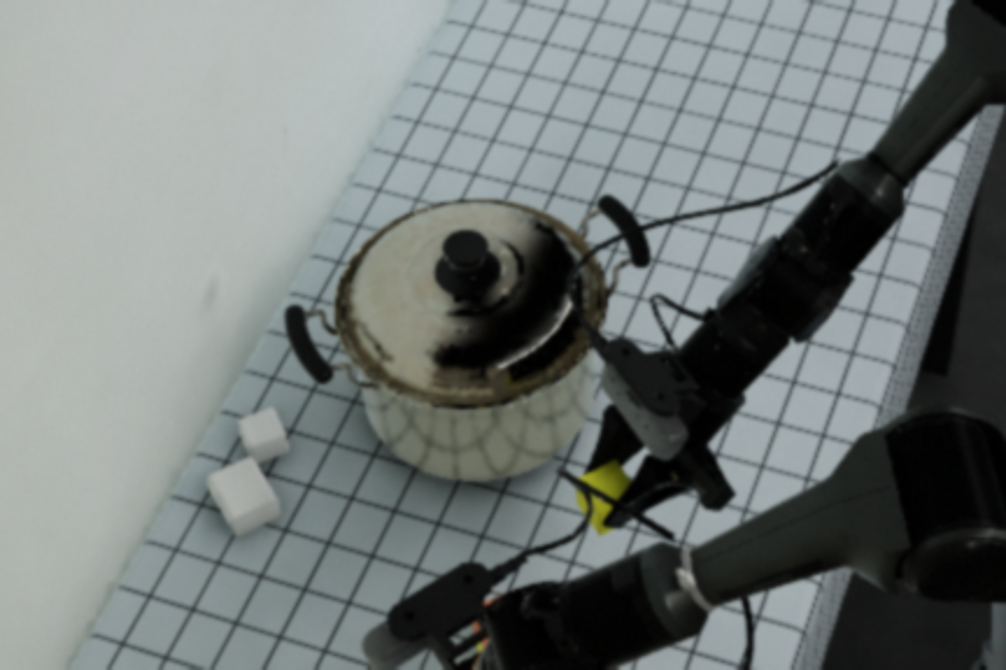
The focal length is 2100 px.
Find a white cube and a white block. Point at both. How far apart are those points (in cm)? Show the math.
White cube: at (268, 433), depth ≈ 173.1 cm
White block: at (241, 489), depth ≈ 169.6 cm
Offset across the image ≈ 4.7 cm
Depth offset = 173.1 - 169.6 = 3.5 cm
Distance = √(offset across the image² + depth offset²) = √(4.7² + 3.5²) = 5.9 cm
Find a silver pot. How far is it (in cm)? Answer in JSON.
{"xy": [434, 429], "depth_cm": 166.8}
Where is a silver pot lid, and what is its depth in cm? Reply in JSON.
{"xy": [450, 317], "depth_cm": 163.7}
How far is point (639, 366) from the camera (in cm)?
147.8
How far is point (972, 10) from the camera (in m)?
1.469
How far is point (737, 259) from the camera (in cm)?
187.4
